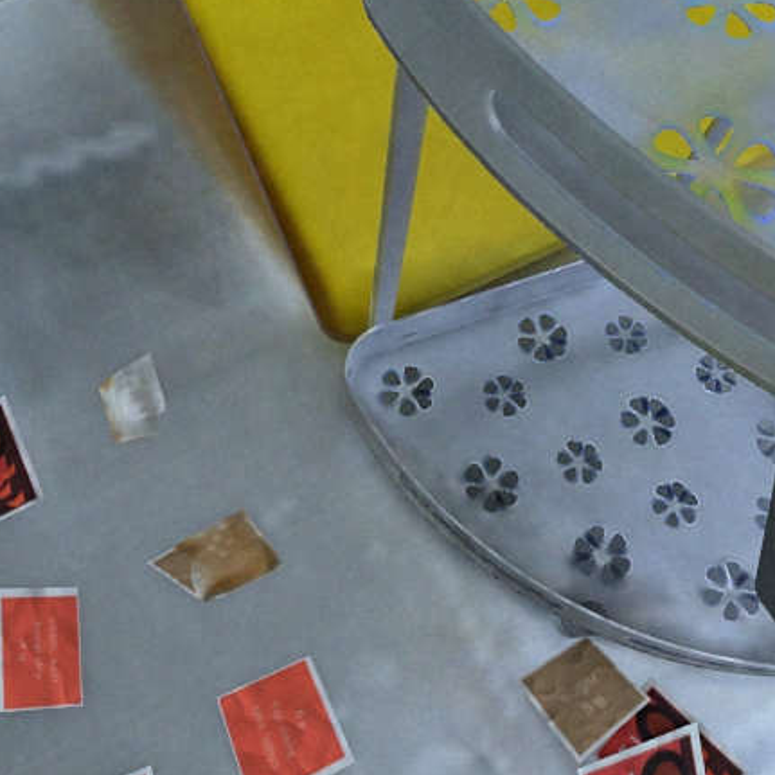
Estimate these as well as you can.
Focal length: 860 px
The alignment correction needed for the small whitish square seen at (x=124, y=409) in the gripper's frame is 4.7 inches to the left and 6.6 inches down.
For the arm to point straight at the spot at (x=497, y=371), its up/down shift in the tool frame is 5.6 inches down.
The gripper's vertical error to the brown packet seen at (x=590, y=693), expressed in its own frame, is 10.9 inches down.
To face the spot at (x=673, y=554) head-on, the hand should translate 6.3 inches to the right and 8.4 inches down.
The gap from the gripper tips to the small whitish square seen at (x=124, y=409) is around 16.5 inches.
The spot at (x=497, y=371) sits 15.4 inches from the gripper's fingertips.
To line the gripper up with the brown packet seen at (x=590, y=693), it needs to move 4.7 inches to the right.
